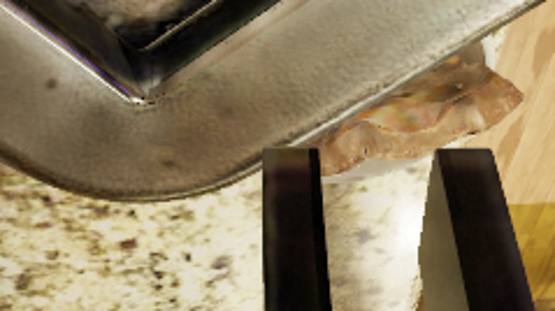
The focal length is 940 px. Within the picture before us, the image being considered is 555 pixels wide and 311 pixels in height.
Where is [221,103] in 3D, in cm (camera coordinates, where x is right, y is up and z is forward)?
(-0.9, 0.8, 15.1)

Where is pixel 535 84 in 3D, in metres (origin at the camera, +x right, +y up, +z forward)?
(0.487, 0.135, 1.791)

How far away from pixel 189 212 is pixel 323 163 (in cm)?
17.5

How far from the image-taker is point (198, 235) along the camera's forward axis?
507 mm

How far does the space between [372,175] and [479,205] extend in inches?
11.28

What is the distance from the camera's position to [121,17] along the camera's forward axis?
15.1 cm

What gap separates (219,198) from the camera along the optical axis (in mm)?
486

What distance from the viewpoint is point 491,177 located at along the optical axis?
109 mm

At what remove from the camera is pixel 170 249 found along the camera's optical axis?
514 millimetres

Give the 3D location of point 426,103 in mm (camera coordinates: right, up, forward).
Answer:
(51, 18, 324)

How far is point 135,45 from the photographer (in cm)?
15.6

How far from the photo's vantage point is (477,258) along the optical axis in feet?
0.331

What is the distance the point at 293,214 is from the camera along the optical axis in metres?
0.104

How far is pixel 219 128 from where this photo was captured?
15.5 centimetres
